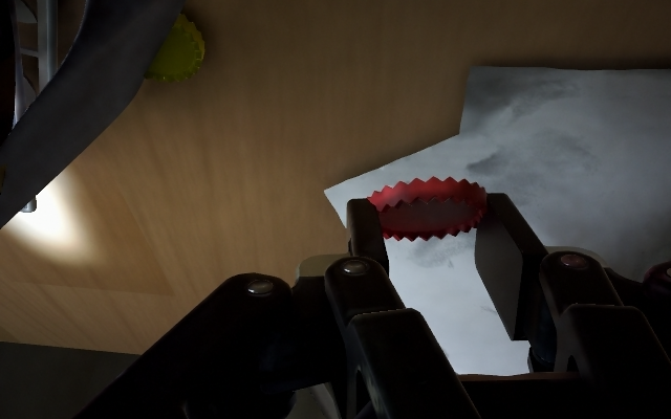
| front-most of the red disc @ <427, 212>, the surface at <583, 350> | the surface at <583, 350> |
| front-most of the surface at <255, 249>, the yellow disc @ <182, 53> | the yellow disc @ <182, 53> |
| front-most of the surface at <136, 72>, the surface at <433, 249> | the surface at <136, 72> |
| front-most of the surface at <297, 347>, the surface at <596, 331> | the surface at <596, 331> |
